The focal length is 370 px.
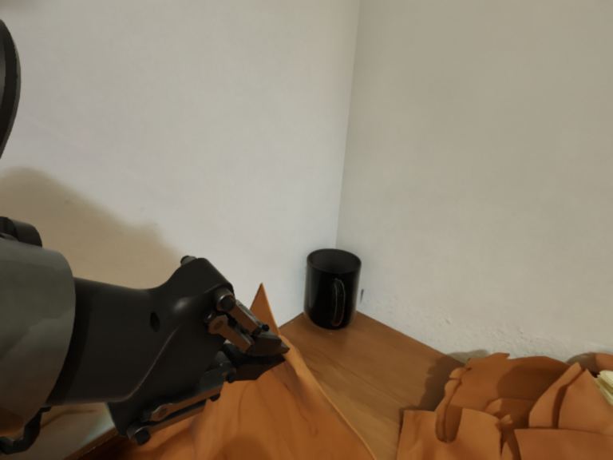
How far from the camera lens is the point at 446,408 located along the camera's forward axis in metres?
0.423

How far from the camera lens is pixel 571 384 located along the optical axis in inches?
14.93

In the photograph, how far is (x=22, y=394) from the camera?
0.106 meters

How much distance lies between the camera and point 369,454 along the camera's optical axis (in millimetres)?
229

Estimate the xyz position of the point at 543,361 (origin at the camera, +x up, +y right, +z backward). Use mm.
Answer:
(-155, 279, -440)

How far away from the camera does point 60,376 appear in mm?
128

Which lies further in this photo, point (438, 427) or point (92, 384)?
point (438, 427)

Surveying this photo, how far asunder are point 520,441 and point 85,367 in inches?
14.64

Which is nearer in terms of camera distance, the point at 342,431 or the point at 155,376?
the point at 155,376

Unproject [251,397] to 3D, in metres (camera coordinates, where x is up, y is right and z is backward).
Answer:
(-0.161, -0.053, -0.358)

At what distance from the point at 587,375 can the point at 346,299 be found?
292 mm

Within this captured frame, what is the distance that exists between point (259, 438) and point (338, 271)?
32.8 centimetres

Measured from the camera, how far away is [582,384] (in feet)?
1.255

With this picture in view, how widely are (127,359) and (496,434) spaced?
0.365 metres

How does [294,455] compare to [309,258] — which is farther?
[309,258]

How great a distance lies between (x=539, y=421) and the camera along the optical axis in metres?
0.355

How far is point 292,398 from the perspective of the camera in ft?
0.985

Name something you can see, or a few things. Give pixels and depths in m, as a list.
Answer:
- black mug (328,278): 0.539 m
